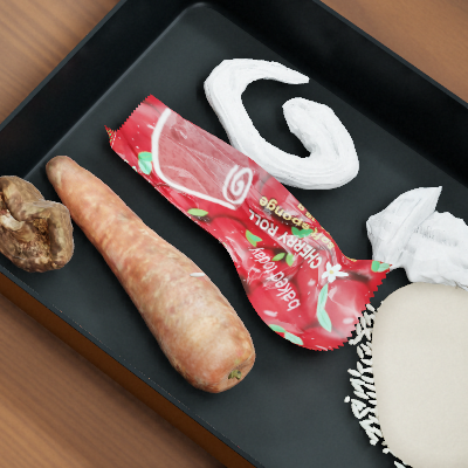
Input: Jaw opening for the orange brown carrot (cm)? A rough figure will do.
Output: 3cm
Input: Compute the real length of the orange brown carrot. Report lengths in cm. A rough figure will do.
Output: 11cm
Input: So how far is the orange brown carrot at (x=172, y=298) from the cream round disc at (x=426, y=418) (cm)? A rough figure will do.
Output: 11cm
